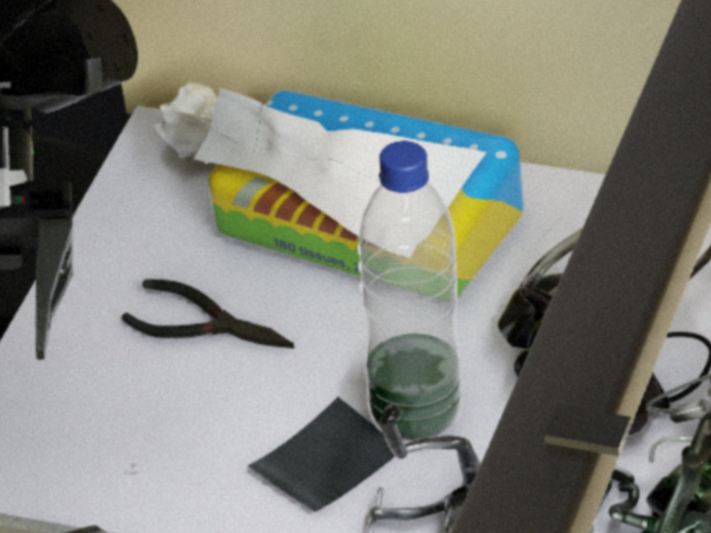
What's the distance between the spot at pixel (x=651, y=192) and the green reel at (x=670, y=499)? About 1.8 ft.
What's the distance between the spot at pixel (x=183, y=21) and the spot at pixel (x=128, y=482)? About 1.3 ft.
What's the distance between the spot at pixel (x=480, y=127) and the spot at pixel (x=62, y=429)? About 1.3 ft.
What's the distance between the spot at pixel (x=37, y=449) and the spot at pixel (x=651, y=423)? About 1.3 ft.
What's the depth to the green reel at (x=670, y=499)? About 7.2 ft.
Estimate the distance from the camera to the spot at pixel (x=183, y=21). About 8.3 ft.
